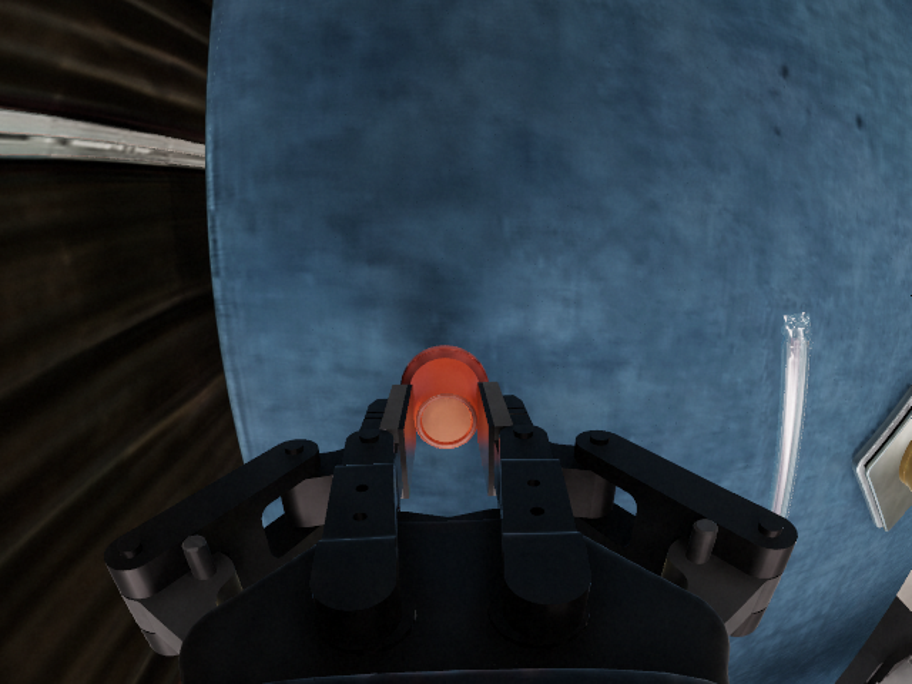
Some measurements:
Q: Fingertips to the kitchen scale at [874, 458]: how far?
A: 11.7 inches
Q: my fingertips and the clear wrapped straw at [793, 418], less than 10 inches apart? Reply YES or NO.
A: YES
